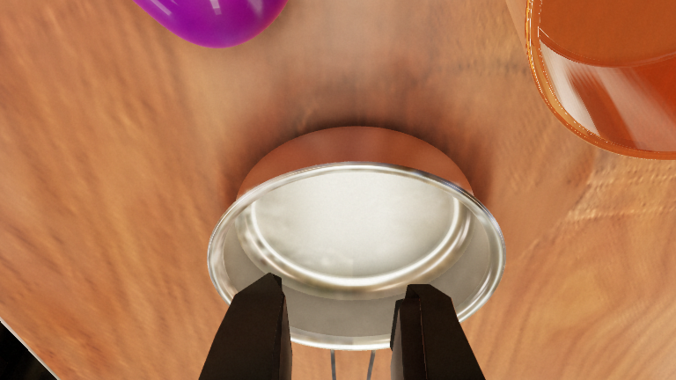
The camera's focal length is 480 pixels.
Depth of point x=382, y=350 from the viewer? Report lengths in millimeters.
Around 252 millimetres
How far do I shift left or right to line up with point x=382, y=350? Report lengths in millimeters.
Right: 23 millimetres
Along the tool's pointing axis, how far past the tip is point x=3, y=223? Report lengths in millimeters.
Around 70 millimetres
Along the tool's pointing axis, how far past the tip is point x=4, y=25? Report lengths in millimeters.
Around 69 millimetres
